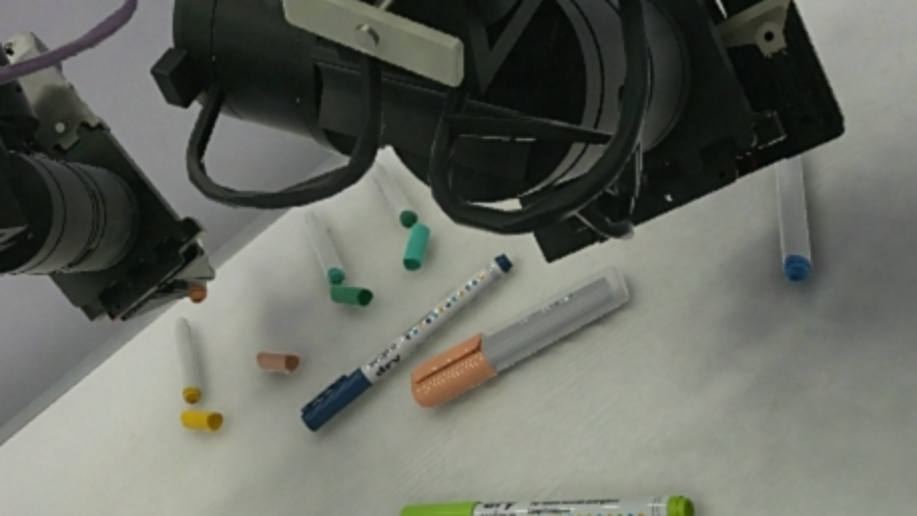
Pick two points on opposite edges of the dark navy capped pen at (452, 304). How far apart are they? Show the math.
True size ≈ 10.2 cm
Edges: (365, 376), (509, 259)
Size in the image = sqrt((509 - 365)^2 + (376 - 259)^2) = 186 px
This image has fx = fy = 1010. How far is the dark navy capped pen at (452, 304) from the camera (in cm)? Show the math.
Distance = focal length * true size / size in the image = 1010 * 10.2 / 186 = 55.4 cm
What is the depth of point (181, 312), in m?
0.774
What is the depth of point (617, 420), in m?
0.443
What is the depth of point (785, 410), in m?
0.396
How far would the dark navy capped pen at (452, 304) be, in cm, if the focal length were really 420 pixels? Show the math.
Distance = focal length * true size / size in the image = 420 * 10.2 / 186 = 23.0 cm
